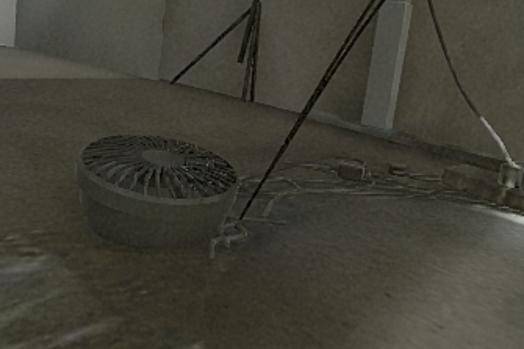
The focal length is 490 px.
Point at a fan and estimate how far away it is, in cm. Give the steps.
Position in the image: (191, 194)
Endpoints: (80, 187), (236, 199)
Size in the image = √((236 - 80)² + (199 - 187)²) = 156 px
True size ≈ 18.3 cm
Depth = focal length × true size / size in the image = 490 × 18.3 / 156 = 57.5 cm
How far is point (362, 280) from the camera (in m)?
0.56
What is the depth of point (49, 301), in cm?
44.3
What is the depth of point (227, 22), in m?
1.81
